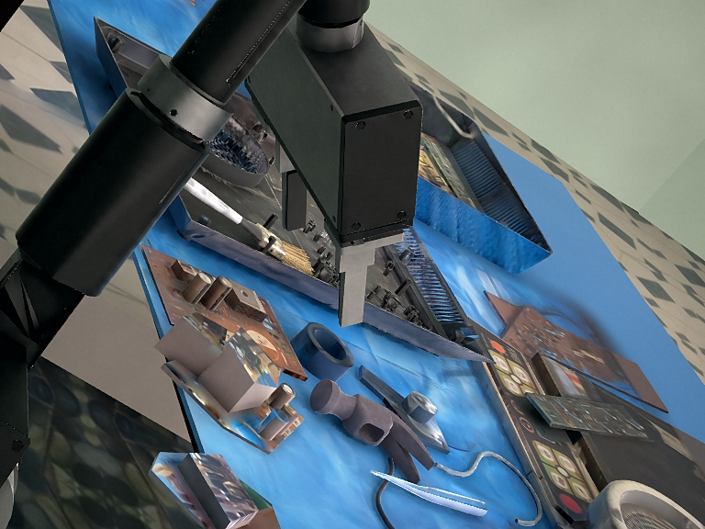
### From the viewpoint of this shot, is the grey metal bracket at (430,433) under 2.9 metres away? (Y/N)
Y

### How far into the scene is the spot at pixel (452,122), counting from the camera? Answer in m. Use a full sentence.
The range from the camera to the spot at pixel (452,122) is 2.40 metres.

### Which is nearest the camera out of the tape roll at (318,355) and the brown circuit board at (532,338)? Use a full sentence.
Between the tape roll at (318,355) and the brown circuit board at (532,338), the one closer to the camera is the tape roll.

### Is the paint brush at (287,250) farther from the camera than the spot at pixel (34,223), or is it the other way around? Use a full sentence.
Of the paint brush at (287,250) and the spot at pixel (34,223), the one with the larger depth is the paint brush at (287,250).

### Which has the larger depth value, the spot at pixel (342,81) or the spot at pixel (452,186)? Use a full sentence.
Between the spot at pixel (342,81) and the spot at pixel (452,186), the object deeper in the scene is the spot at pixel (452,186).

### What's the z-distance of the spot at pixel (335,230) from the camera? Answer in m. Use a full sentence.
The spot at pixel (335,230) sits 1.11 metres from the camera.

